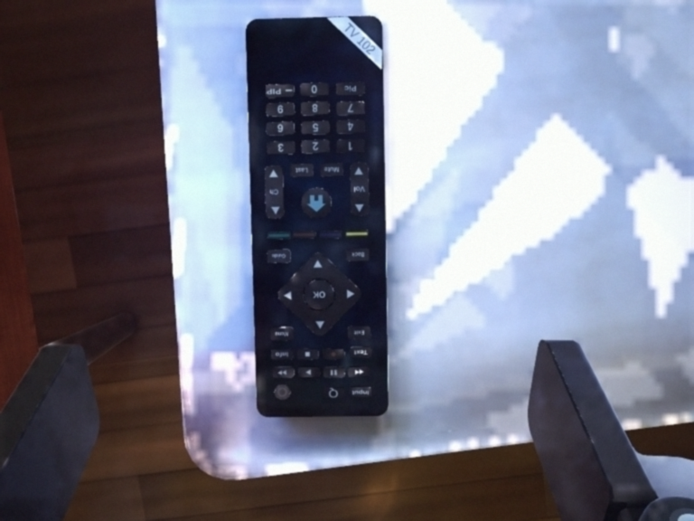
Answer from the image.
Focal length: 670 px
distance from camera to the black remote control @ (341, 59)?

265 millimetres.

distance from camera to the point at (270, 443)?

305 millimetres.

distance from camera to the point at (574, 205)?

294 millimetres.

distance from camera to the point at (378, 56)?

264 millimetres.

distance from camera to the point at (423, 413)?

303 millimetres.

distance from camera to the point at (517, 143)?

293 millimetres.

